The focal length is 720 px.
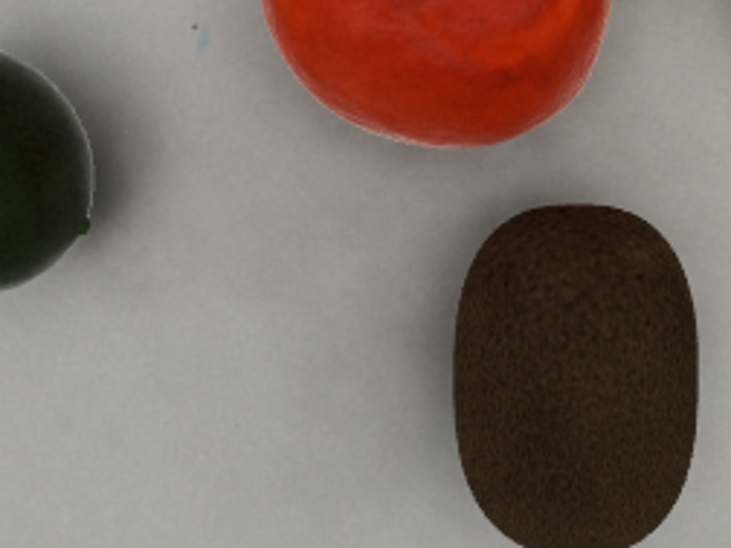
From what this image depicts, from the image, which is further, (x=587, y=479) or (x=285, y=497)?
(x=285, y=497)

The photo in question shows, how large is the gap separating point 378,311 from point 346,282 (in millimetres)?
11

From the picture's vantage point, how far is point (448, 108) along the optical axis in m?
0.128

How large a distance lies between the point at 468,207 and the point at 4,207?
0.353ft

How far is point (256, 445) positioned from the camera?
188 millimetres

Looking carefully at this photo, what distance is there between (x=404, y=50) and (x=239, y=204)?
75 millimetres

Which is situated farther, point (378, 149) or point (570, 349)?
point (378, 149)

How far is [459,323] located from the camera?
0.477 feet

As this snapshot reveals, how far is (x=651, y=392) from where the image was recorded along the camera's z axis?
122 mm

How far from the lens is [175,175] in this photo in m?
0.182

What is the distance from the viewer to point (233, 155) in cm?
18.0

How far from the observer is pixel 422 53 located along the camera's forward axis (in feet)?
0.395

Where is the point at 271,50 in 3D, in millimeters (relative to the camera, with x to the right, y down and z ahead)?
(-25, -56, 176)

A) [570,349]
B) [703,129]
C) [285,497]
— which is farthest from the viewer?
[285,497]

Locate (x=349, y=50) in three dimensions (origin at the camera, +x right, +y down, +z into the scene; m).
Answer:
(-0.004, -0.039, 0.122)

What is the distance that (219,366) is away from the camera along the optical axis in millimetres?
187

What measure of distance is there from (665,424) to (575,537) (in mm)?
29

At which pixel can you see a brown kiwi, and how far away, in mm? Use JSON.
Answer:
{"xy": [552, 311], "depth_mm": 125}
